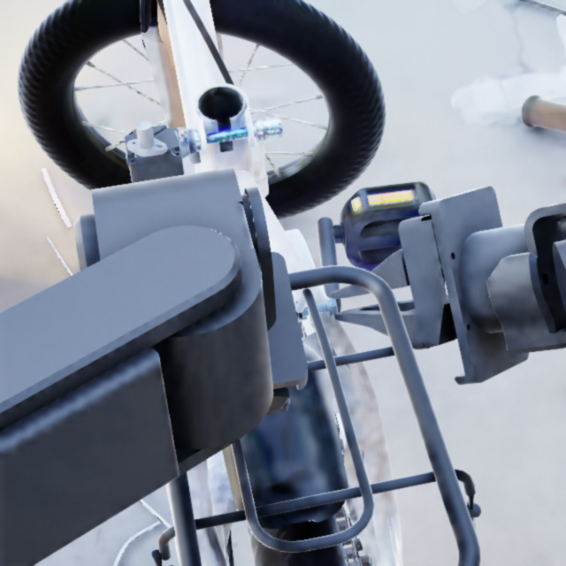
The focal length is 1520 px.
### Give the depth of the white bicycle at (215, 99) relative to the camera. Tell me briefly.
Around 91.8 cm.

### I'd like the distance from the camera to the spot at pixel (35, 420). Answer in a sentence.
It's 50.0 cm away.

### Which is farther from the spot the photo was taken from, the spot at pixel (191, 434) or the spot at pixel (356, 562)? Answer in a sentence.
My answer is the spot at pixel (356, 562).

### Could you estimate how far the spot at pixel (48, 11) is from the camera? Tell me briefly.
Estimated at 192.0 cm.

### I need the actual distance from the spot at pixel (44, 564) to the spot at pixel (191, 434), not the on-screen one. Answer in a sentence.
I get 67.2 cm.

### Which one's further back, the spot at pixel (60, 252) or the spot at pixel (44, 564)? Answer in a sentence.
I think the spot at pixel (60, 252).

### Find the distance between the spot at pixel (423, 543) and the camera. Answer in a sentence.
The spot at pixel (423, 543) sits about 118.0 cm away.

### what is distance between the spot at pixel (356, 562) and the white bicycle at (215, 99)
Answer in a sentence.
The distance is about 31.3 cm.

